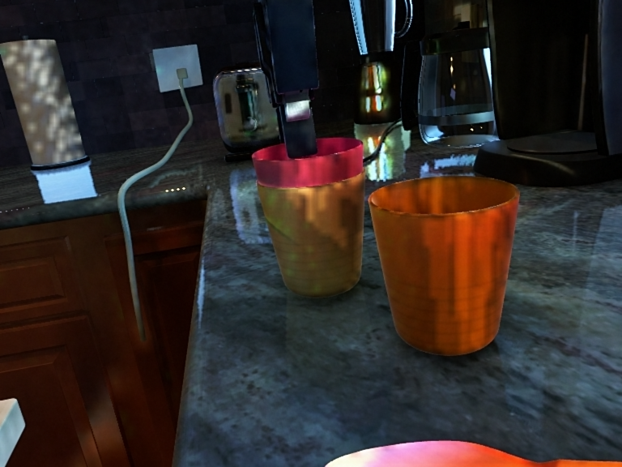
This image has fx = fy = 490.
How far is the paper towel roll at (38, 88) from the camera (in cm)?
106.2
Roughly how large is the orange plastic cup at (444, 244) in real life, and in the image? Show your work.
Physical size ≈ 10.5 cm
Edge pixels: (444, 176), (444, 354)
Size in the image = 354 − 176 = 178 px
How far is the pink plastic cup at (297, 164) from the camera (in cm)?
32.7
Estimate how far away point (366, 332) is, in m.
0.302
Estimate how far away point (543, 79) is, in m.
0.684
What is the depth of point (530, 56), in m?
0.666
